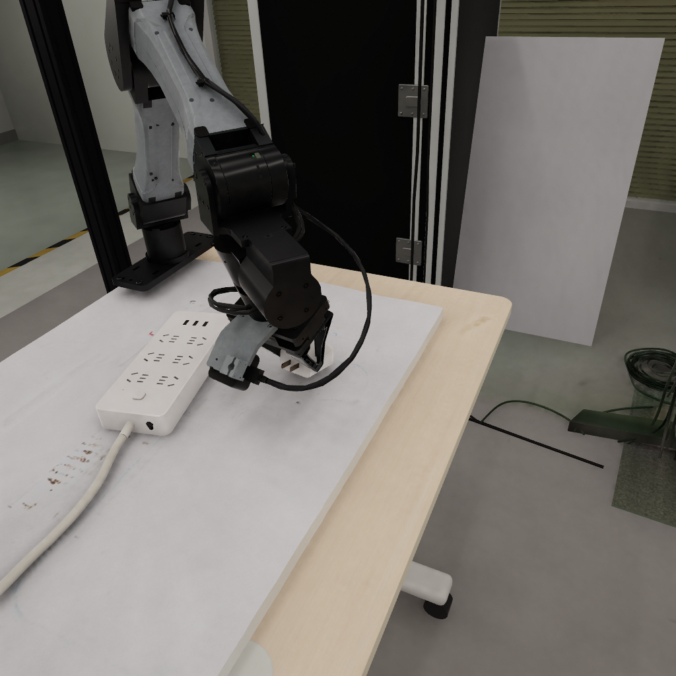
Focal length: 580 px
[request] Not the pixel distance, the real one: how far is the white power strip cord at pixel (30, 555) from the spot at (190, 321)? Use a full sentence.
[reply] The distance from the white power strip cord at pixel (30, 555) to the spot at (190, 321) is 35.5 centimeters.
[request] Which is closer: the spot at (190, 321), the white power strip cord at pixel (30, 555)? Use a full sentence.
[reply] Comparing the spot at (190, 321) and the white power strip cord at pixel (30, 555), the smaller distance from the camera belongs to the white power strip cord at pixel (30, 555).
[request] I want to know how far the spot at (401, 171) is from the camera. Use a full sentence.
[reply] The camera sees the spot at (401, 171) at a depth of 170.1 centimeters.
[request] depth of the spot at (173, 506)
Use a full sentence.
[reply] Seen from the camera, the spot at (173, 506) lies at a depth of 55.6 centimeters.
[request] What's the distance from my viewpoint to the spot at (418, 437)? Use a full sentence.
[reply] From the lens, the spot at (418, 437) is about 64.4 centimeters away.
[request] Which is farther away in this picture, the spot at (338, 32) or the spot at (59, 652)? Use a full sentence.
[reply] Ranking the spot at (338, 32) and the spot at (59, 652) by depth, the farther comes out as the spot at (338, 32).
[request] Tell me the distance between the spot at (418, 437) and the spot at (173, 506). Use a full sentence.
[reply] The spot at (418, 437) and the spot at (173, 506) sit about 26.9 centimeters from each other.
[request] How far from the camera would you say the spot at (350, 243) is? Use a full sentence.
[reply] The distance from the camera to the spot at (350, 243) is 191.2 centimeters.
